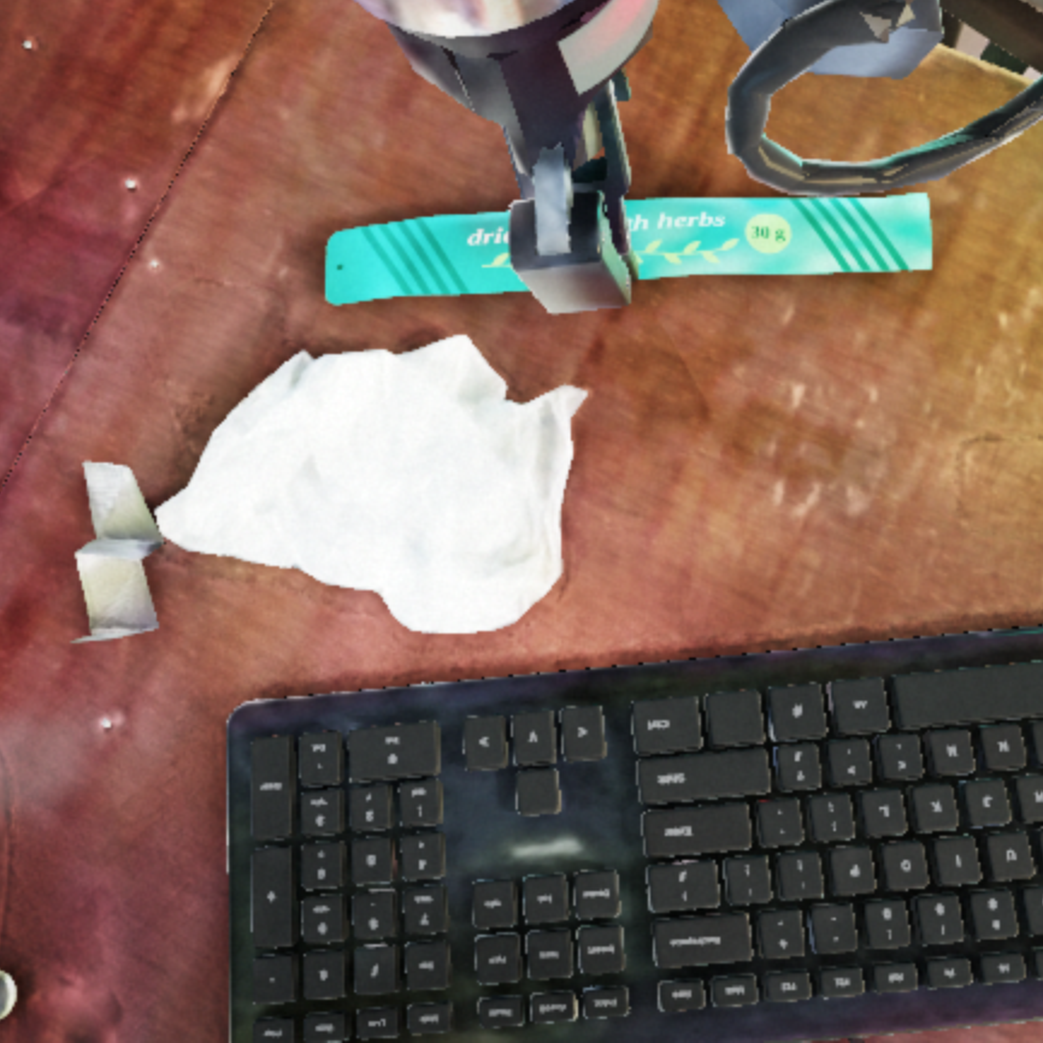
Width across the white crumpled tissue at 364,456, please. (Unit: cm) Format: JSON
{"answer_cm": 14.4}
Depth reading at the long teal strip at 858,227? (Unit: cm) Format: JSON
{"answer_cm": 51.7}
